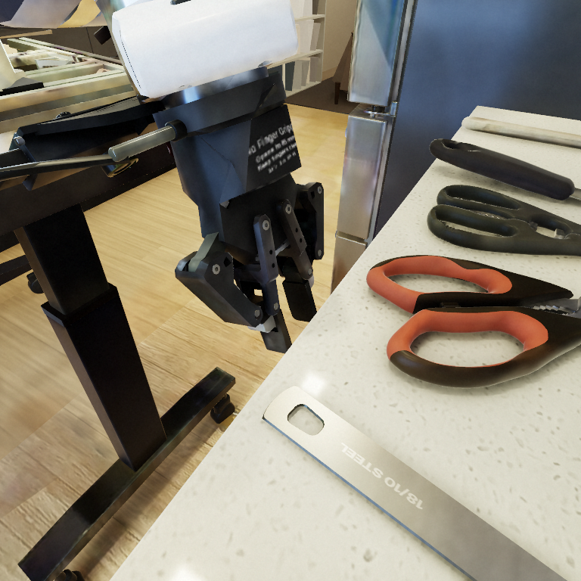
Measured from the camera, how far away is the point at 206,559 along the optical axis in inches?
5.07

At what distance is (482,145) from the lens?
43.5 centimetres

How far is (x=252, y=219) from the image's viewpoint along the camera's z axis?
0.790 ft

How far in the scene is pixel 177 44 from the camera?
0.137m

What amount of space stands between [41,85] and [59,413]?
100.4 cm

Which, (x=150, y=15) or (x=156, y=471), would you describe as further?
(x=156, y=471)

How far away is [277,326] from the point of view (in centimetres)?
27.6

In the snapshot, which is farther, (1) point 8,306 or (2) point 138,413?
(1) point 8,306

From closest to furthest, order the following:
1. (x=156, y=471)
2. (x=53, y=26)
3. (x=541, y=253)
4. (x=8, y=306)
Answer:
1. (x=53, y=26)
2. (x=541, y=253)
3. (x=156, y=471)
4. (x=8, y=306)

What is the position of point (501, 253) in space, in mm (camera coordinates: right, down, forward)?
(146, -26, 271)

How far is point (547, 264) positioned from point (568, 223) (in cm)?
5.0

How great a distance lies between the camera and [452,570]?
0.128 m

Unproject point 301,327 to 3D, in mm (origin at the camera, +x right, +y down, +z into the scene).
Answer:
(42, 142, 1489)

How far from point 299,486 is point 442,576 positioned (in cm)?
5.3

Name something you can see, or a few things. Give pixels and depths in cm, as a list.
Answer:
- wooden slotted spatula (514, 131): 44.9 cm
- black scissors (508, 222): 28.1 cm
- red handled shears (507, 297): 21.2 cm
- black spatula (565, 189): 32.1 cm
- steel ladle (514, 563): 12.6 cm

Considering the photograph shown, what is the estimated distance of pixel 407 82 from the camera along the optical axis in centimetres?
59.0

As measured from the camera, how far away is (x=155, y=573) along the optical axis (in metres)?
0.126

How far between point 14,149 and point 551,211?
1.230 ft
